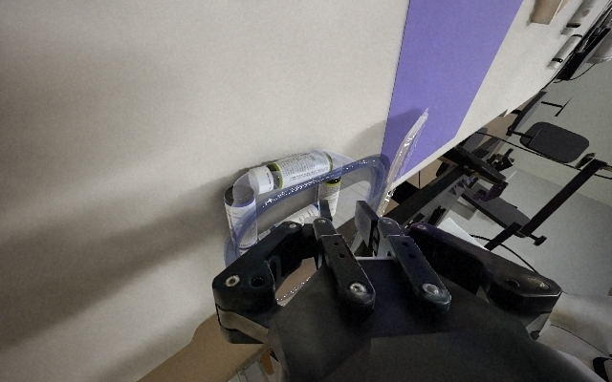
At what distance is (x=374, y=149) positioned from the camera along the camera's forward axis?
269 millimetres

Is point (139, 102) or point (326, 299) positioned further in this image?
point (139, 102)

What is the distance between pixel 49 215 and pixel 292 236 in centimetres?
13.2

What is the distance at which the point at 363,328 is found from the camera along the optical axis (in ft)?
0.203

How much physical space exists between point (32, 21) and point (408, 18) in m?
0.234

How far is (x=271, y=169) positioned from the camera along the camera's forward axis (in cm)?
15.8

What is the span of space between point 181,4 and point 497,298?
18.6 cm

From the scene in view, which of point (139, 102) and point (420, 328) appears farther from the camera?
point (139, 102)

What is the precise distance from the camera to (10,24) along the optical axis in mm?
71

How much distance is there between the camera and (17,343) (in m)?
0.136

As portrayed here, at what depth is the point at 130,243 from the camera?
0.142 meters

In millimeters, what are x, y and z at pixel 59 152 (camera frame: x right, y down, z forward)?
(-120, -19, 96)

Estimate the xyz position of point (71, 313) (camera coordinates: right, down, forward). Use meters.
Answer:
(-0.174, 0.091, 0.146)

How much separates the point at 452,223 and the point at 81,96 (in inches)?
27.61

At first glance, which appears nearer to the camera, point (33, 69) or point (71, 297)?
point (33, 69)

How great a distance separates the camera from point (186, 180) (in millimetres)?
141

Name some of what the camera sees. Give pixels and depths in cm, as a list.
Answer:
- green banded bottle (269, 167): 16.0 cm

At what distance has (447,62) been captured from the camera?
25.0 centimetres
